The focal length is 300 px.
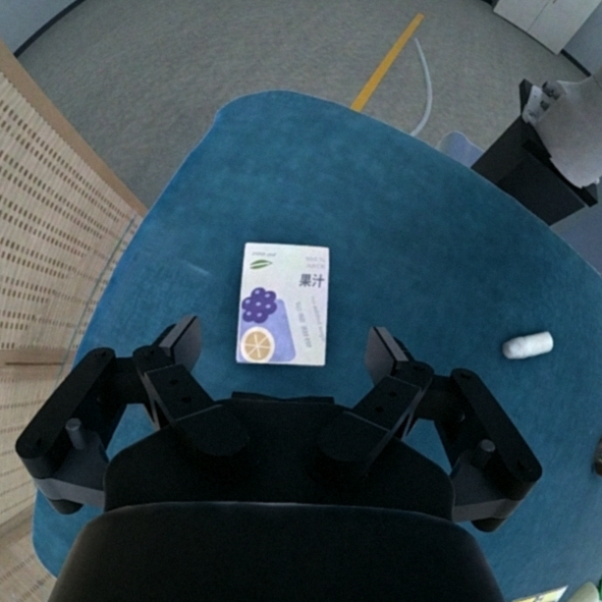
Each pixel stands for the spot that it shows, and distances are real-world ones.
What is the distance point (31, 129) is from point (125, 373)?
1.813 ft

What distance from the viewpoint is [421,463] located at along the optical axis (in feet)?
0.200

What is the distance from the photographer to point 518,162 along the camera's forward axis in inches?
13.31

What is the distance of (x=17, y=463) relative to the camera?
1.332ft

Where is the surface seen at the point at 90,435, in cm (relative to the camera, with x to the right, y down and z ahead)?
(-5.9, 3.8, 6.3)

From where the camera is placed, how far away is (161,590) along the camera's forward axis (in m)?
0.015

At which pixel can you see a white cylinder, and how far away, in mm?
(542, 345), 243 mm

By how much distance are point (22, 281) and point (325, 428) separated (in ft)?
2.086

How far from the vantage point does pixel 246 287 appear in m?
0.209

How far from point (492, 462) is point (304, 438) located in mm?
53

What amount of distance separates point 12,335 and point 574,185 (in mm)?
1021

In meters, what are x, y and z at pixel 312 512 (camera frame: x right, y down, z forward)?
(0.001, 0.022, 0.025)

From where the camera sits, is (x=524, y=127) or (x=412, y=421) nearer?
(x=412, y=421)

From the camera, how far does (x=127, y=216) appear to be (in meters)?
0.720

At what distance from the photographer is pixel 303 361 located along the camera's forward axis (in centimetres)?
20.3

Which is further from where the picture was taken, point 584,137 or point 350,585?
point 584,137

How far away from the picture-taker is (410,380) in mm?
96

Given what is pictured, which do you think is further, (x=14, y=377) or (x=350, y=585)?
(x=14, y=377)
